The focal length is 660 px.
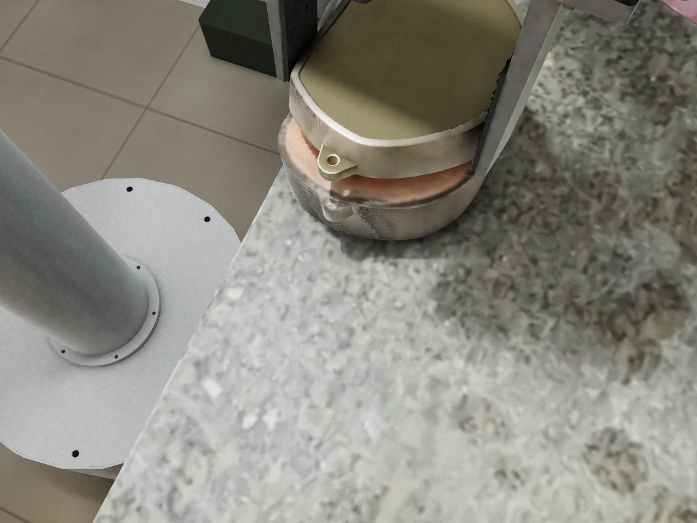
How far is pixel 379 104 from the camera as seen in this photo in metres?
0.26

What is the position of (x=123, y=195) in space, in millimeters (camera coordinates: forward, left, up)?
(1177, 406, 118)

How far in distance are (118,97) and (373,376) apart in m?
1.50

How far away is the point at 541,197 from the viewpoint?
317mm

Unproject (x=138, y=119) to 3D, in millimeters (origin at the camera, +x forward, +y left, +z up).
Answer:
(1567, 504, 341)

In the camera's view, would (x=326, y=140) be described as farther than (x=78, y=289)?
No

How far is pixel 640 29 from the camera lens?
352mm

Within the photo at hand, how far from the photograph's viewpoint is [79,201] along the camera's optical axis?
3.860 ft

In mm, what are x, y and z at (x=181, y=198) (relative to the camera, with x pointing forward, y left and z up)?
(1169, 298, 113)

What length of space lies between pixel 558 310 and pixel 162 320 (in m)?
0.89

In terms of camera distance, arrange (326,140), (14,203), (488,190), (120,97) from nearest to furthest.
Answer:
(326,140) < (488,190) < (14,203) < (120,97)

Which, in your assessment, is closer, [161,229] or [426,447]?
[426,447]

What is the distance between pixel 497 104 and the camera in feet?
0.73

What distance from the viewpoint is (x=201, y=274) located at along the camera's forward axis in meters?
1.11

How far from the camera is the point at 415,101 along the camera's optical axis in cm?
25.8

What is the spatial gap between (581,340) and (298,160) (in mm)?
147

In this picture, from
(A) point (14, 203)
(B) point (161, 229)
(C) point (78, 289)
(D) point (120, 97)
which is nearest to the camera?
(A) point (14, 203)

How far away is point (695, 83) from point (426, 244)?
16.5 cm

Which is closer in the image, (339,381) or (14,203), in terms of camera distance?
(339,381)

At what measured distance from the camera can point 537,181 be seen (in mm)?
320

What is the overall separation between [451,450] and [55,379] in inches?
37.02

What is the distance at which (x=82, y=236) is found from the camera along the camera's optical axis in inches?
33.11

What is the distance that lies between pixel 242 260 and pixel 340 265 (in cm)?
4.7
